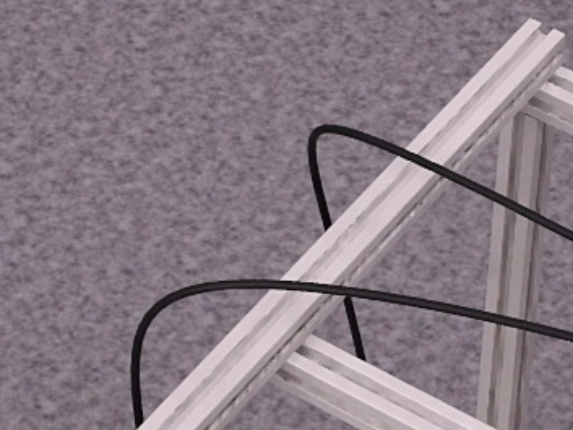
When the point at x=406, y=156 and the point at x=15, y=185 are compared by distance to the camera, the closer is the point at x=406, y=156.
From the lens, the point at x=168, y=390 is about 2.21 meters away.
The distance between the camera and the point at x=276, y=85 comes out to 2.42 meters.
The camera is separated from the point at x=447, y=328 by 2.26 meters.
